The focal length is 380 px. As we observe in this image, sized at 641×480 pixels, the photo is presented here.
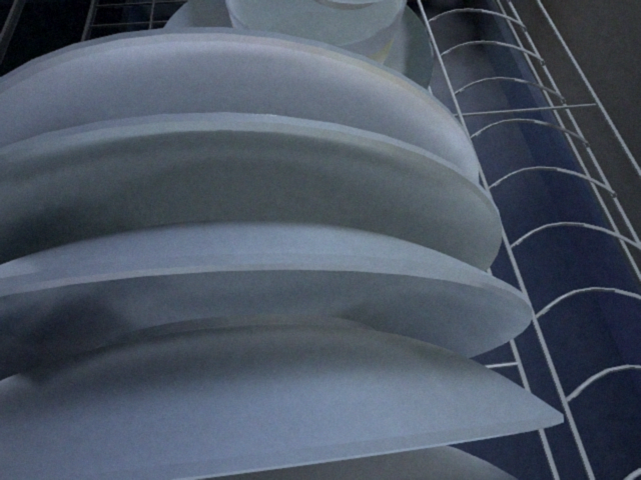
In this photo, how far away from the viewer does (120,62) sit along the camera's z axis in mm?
93

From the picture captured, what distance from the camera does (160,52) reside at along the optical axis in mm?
90

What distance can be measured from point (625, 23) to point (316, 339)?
352mm

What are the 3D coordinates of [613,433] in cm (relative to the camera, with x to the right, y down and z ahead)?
(18.8, 12.4, 24.3)

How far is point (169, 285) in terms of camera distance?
0.137 m

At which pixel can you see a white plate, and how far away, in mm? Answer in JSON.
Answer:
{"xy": [323, 398], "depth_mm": 59}

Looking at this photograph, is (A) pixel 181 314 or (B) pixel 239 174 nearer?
(B) pixel 239 174

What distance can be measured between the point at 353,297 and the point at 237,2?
8.35 inches

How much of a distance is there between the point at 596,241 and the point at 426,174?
258 millimetres

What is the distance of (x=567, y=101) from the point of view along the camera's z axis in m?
0.345

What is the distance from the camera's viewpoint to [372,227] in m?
0.171

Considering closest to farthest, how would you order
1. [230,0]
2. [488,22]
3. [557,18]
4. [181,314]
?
[181,314]
[230,0]
[557,18]
[488,22]

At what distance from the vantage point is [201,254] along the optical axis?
0.058m

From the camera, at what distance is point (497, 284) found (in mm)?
82

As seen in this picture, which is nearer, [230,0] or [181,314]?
[181,314]

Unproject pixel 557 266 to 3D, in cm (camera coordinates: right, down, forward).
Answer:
(18.4, 2.1, 29.4)

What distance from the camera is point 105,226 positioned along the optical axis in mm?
148

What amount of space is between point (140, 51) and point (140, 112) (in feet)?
0.158
